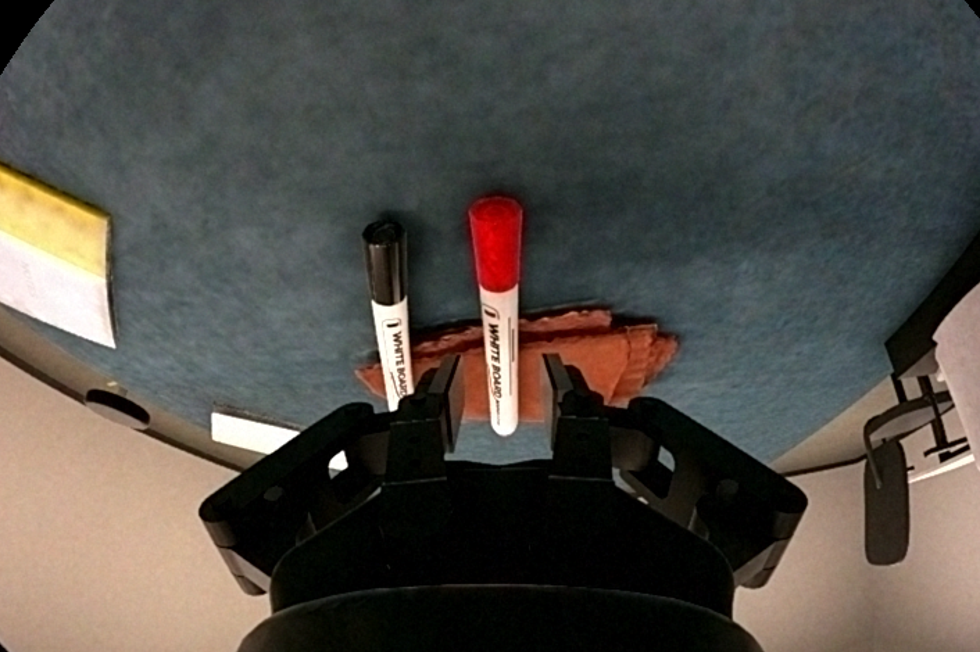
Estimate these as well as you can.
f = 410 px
You point straight at the red marker @ 497,326 after moving 2 millimeters to the left and 19 millimeters up.
Right now, the black marker @ 399,371 is 62 millimeters from the gripper tips.
Along the camera's viewing axis, the point at 206,397 is 287 millimeters out.
The gripper's remaining advance to be level with the red marker @ 497,326 is 12 millimeters.
Measured along the approach axis, the fingertips are short of the point at 711,282 by 25 millimeters.
In the gripper's forward direction, the gap from the tips to the point at 836,300 measures 26 millimeters.
